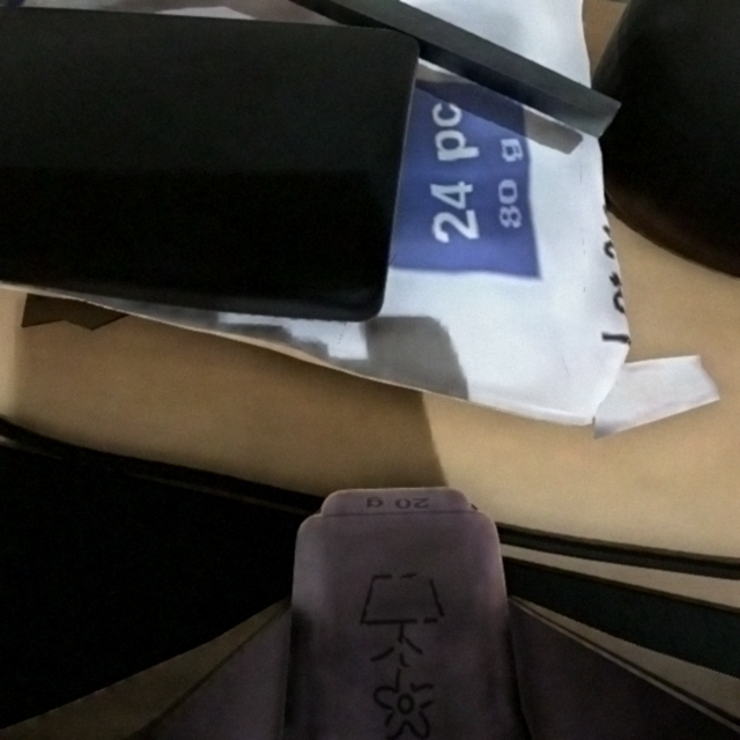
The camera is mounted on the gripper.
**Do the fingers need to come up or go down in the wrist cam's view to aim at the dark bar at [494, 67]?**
up

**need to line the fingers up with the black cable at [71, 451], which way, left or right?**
left

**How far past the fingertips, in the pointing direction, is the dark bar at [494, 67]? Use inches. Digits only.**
4

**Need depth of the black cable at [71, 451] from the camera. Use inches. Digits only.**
5

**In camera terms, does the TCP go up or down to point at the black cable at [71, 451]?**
up

